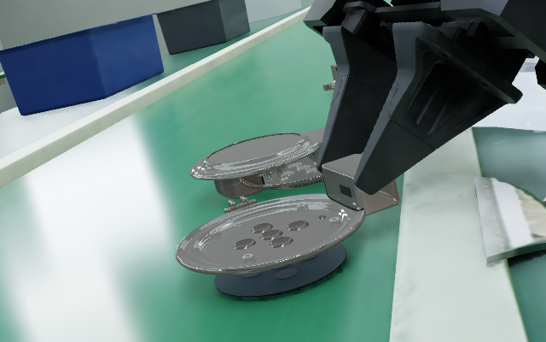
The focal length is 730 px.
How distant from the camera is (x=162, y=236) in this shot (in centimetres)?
44.8

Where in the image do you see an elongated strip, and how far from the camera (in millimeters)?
(510, 213), 295 millimeters

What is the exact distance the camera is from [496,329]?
215mm

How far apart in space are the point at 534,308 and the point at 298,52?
1.188 m

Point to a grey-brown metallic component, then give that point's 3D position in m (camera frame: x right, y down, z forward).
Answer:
(223, 162), at (-0.031, -0.005, 0.467)

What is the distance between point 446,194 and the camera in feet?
1.122

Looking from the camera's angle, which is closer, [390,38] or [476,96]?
[476,96]

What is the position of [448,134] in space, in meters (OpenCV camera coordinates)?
(0.079, -0.016, 0.329)

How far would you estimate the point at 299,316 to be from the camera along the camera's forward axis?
0.971ft

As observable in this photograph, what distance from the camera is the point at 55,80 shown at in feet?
4.131

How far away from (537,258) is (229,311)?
0.422ft

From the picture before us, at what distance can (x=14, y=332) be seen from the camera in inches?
13.90

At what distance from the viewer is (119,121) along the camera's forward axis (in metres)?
1.025

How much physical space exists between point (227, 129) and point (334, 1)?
0.373m

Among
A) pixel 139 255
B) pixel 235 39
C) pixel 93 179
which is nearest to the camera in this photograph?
pixel 139 255

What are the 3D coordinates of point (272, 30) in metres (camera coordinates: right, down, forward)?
(-0.001, -0.397, 2.076)

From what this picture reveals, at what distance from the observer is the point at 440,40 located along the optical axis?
0.976ft

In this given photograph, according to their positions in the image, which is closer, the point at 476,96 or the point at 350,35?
the point at 476,96

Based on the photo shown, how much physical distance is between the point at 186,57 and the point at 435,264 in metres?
1.585
